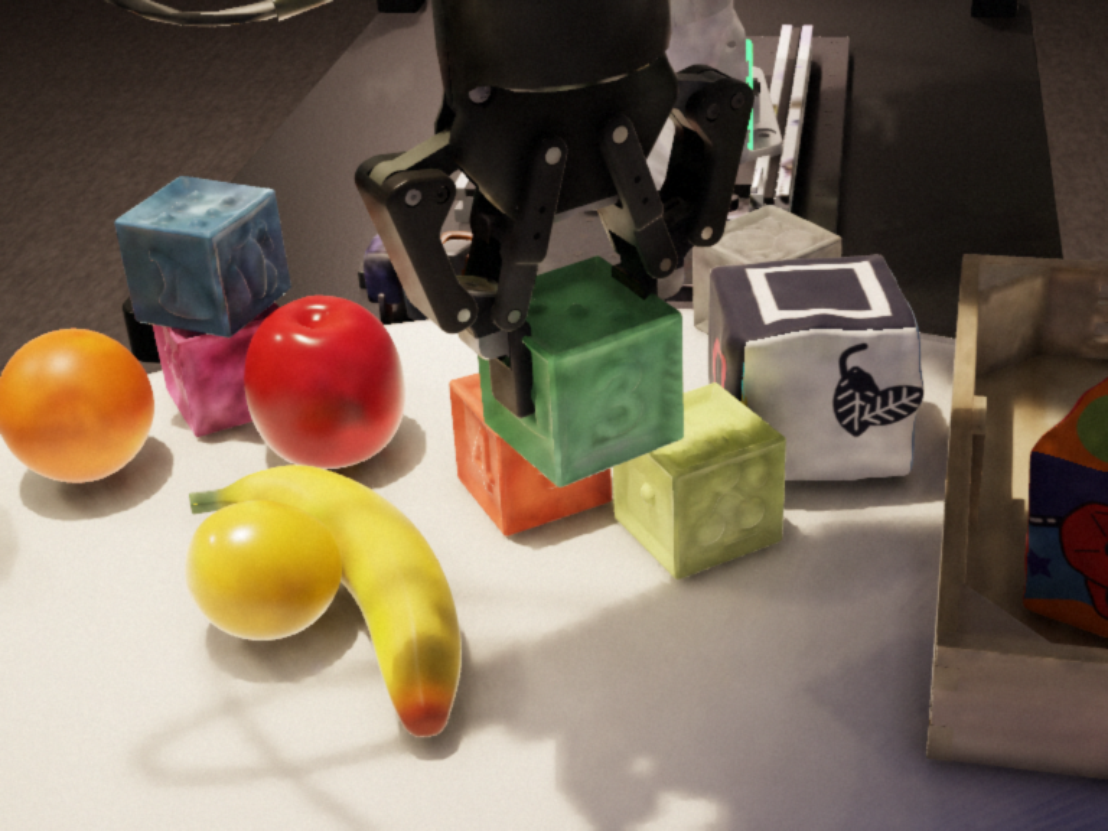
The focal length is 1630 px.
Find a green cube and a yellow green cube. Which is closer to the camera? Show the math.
Green cube: pixel (610, 371), depth ≈ 55.3 cm
Yellow green cube: pixel (707, 475), depth ≈ 65.7 cm
Depths: 55.3 < 65.7
Answer: green cube
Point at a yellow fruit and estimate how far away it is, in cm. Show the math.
Position in the image: (277, 563)
Edge pixels: (184, 570), (341, 570)
Size in pixels = 341 − 184 = 157 px
True size ≈ 6.1 cm
Depth = focal length × true size ÷ size in pixels = 1630 × 6.1 ÷ 157 = 63.3 cm
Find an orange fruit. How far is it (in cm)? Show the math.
Position in the image: (84, 404)
Edge pixels: (77, 328), (77, 481)
Size in pixels = 481 − 328 = 153 px
True size ≈ 6.9 cm
Depth = focal length × true size ÷ size in pixels = 1630 × 6.9 ÷ 153 = 73.5 cm
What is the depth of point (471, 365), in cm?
83.3
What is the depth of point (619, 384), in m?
0.56
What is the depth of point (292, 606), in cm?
62.7
